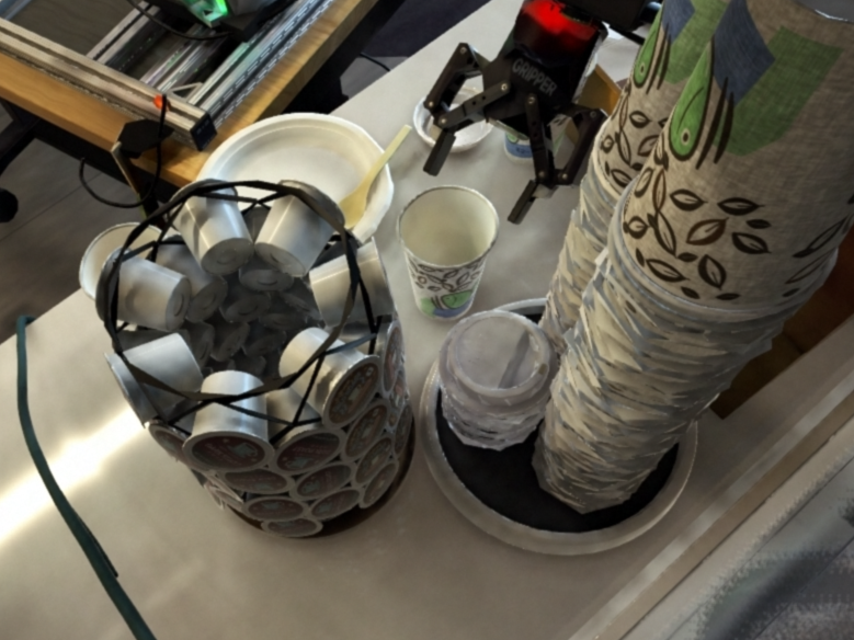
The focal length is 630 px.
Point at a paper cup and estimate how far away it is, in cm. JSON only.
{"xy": [435, 248], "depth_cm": 63.1}
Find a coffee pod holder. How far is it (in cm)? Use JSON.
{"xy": [337, 393], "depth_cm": 34.5}
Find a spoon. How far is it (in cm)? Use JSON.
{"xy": [356, 202], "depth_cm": 69.9}
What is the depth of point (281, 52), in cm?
90.6
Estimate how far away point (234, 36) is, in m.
0.885
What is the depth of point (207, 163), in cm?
72.8
